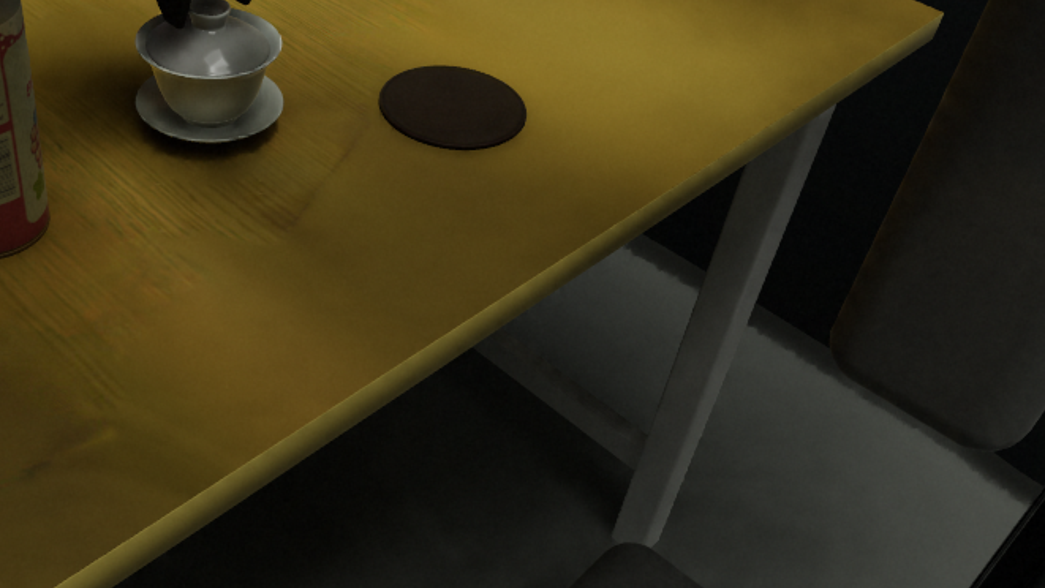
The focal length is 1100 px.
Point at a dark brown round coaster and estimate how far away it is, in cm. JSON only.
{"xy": [446, 116], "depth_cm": 72.7}
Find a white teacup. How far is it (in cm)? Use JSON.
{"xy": [209, 92], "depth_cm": 65.0}
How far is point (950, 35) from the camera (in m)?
1.30
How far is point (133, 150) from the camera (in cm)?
67.5
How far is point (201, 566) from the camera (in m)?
1.31
